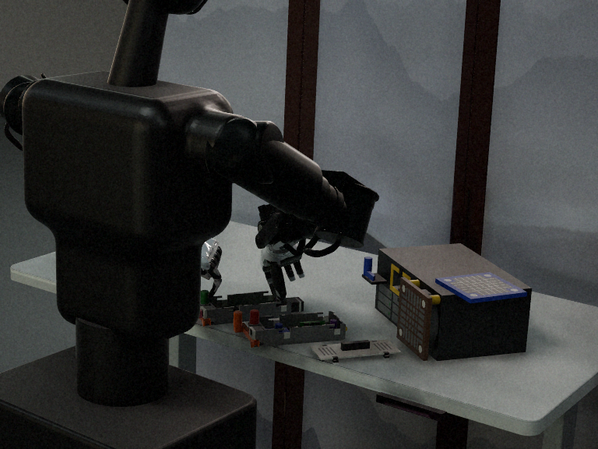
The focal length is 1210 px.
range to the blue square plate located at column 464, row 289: 6.9 feet.
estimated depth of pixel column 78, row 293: 6.2 feet.
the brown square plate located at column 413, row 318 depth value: 7.0 feet.
